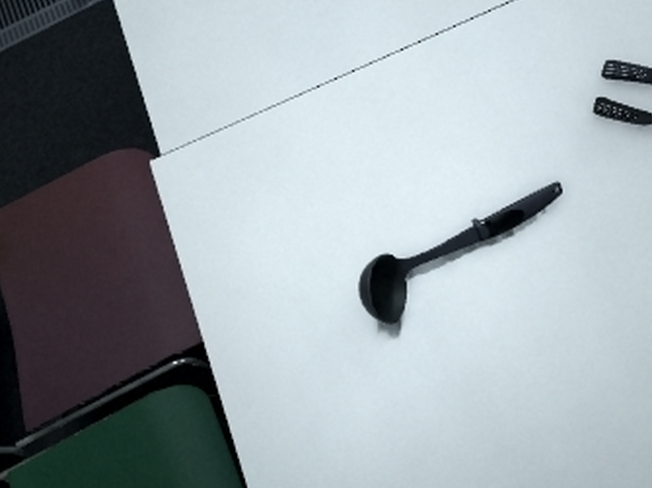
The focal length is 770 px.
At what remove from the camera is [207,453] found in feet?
4.47

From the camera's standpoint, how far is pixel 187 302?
1.45 m

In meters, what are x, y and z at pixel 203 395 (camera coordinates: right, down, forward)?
(-0.208, 0.260, 1.405)

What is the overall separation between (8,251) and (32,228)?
0.203 feet

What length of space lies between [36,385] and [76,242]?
270mm

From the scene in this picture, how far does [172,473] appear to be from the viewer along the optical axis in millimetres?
1355

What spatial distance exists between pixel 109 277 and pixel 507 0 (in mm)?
880

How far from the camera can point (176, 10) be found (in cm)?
131.1

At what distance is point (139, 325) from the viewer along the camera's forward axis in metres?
1.45

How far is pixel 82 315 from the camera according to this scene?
1497 mm

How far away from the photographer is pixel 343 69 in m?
1.20

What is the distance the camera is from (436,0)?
1.20m

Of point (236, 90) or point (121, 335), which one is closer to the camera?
point (236, 90)

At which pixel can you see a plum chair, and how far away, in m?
(80,313), 1.500 m

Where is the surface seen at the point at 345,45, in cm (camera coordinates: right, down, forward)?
(3.1, -31.6, 120.8)

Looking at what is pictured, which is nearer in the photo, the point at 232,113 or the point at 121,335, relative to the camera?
the point at 232,113

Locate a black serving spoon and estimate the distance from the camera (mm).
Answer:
[378,302], 1049 mm

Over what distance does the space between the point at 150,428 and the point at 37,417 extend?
8.40 inches
